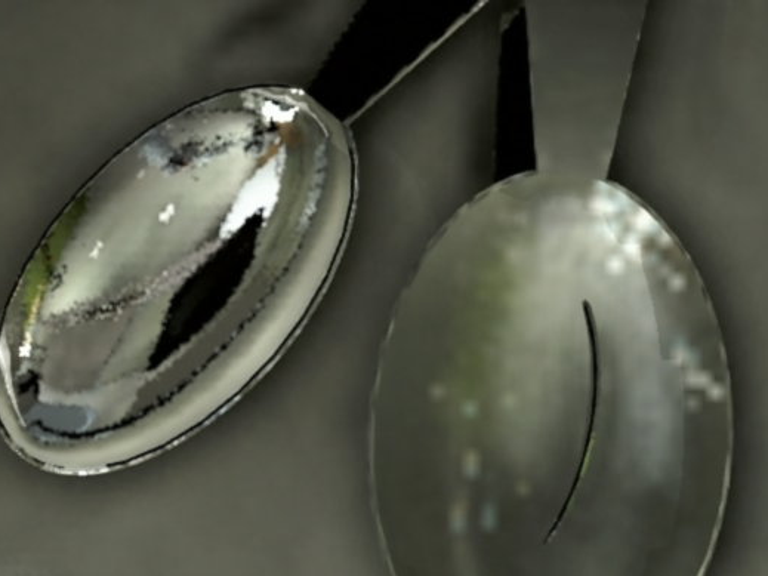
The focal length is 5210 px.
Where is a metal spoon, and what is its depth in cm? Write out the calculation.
Pixel: (586, 397)
Edges: (379, 354), (726, 354)
Apparent size = 726 − 379 = 347 px
True size ≈ 3.3 cm
Depth = focal length × true size / apparent size = 5210 × 3.3 / 347 = 49.5 cm
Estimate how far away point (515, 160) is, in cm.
51.2
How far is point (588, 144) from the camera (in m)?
0.500
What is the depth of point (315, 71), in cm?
51.8
